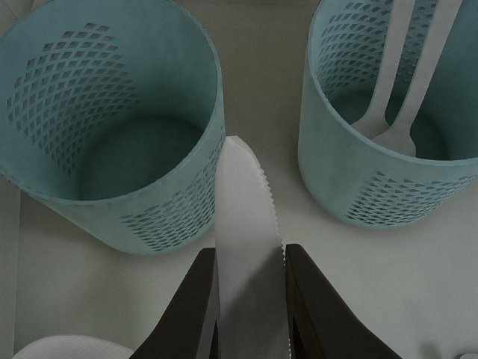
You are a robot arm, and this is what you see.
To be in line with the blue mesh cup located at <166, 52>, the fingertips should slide 3.3 cm left.
